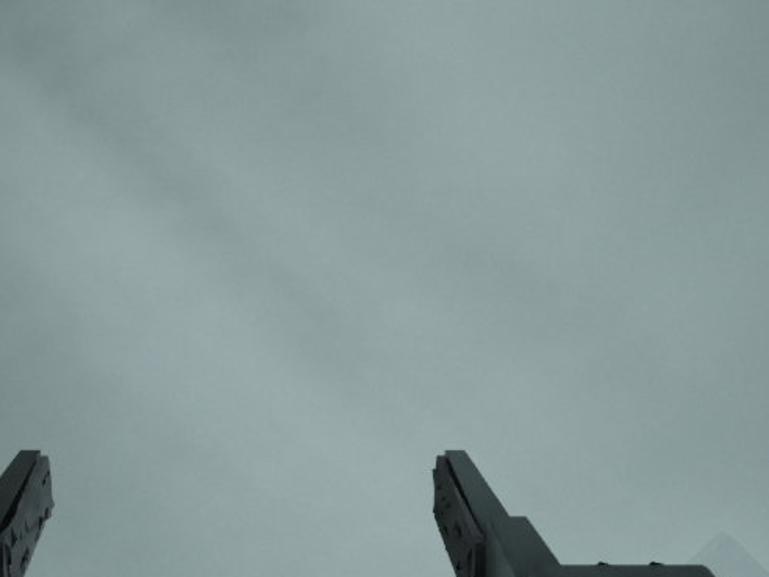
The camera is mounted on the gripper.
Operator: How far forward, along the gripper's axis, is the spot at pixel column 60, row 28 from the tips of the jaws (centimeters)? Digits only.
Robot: 26.6
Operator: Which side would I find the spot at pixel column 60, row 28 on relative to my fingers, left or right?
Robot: left
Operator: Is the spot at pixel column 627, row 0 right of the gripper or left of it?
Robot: right
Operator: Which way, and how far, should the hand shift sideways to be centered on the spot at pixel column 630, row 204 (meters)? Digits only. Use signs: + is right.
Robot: 0.185
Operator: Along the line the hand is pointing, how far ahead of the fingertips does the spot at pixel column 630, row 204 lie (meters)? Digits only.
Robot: 0.267
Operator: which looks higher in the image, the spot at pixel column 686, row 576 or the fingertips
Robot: The fingertips
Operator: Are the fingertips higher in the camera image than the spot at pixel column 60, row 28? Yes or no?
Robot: No
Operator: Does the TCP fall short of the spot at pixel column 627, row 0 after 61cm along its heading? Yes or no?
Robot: No
